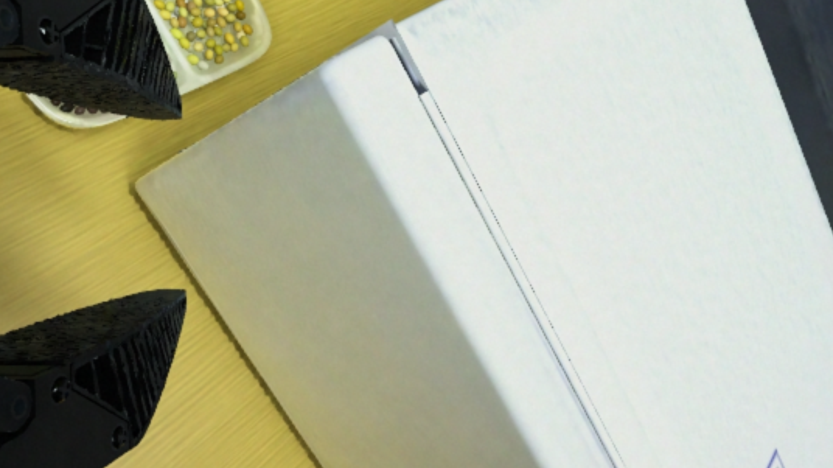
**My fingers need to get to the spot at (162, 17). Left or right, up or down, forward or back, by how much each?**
4.6 in to the left, 4.6 in up, 9.1 in forward

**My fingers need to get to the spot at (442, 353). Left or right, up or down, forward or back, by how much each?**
3.0 in to the right, 2.4 in down, 2.7 in forward

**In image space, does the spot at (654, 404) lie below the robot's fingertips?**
yes

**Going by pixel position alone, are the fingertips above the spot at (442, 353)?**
yes

